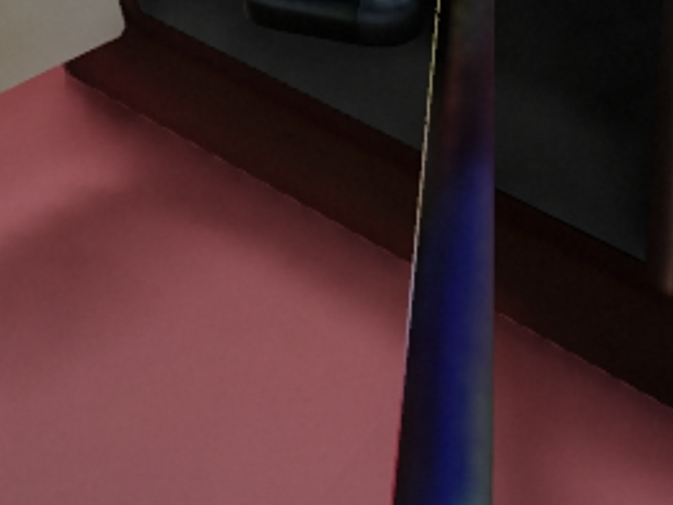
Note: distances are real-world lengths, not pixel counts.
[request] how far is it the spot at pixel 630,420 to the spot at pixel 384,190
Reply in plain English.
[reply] 2.7 inches or so.
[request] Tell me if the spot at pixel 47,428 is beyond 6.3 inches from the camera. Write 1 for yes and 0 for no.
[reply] 1
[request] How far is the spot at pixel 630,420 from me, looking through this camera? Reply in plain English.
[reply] Estimated at 10.3 inches.
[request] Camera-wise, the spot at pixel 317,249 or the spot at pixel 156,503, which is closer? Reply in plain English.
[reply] The spot at pixel 156,503 is nearer.
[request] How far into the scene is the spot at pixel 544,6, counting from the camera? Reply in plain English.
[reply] 11.7 inches or so.
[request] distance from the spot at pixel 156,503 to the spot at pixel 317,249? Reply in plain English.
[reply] That's roughly 2.8 inches.
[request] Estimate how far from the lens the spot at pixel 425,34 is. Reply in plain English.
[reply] Estimated at 11.6 inches.
